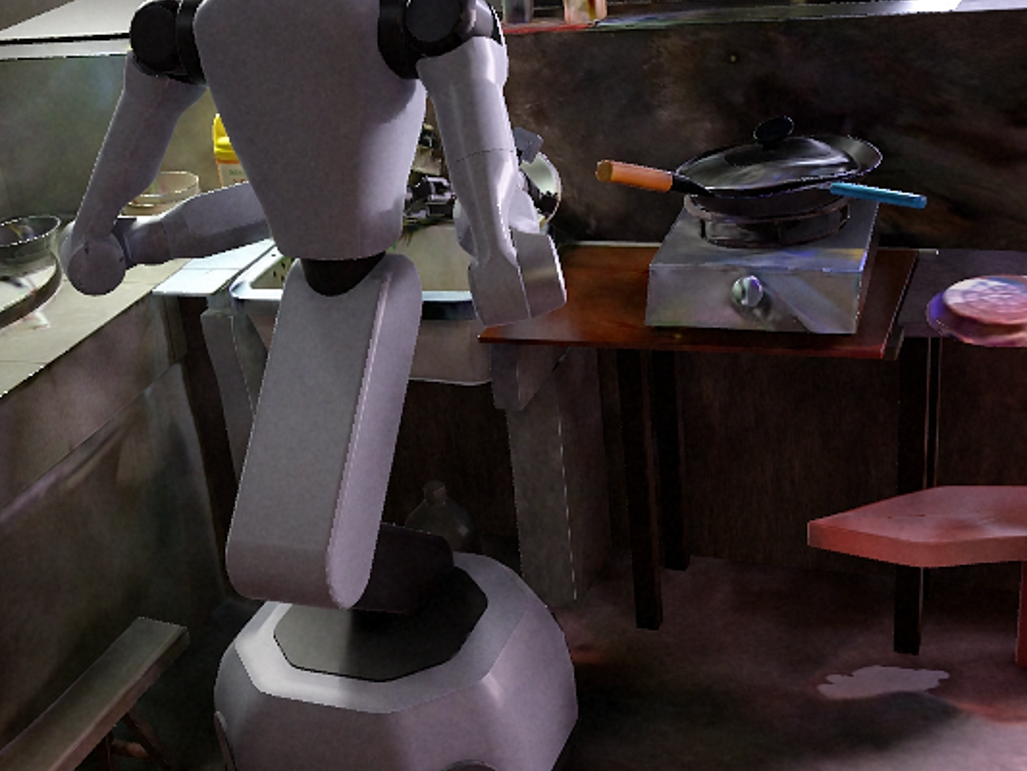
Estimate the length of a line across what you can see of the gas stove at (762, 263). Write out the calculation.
True size ≈ 31.2 cm
Edge pixels: (653, 260), (872, 266)
Size in the image = √((872 − 653)² + (266 − 260)²) = 219 px
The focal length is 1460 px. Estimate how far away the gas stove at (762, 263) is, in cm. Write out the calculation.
Depth = focal length × true size / size in the image = 1460 × 31.2 / 219 = 208.0 cm
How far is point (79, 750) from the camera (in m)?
2.163
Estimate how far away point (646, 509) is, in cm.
253.4
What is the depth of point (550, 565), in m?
2.719
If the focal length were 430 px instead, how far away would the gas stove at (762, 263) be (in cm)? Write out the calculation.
Depth = focal length × true size / size in the image = 430 × 31.2 / 219 = 61.3 cm
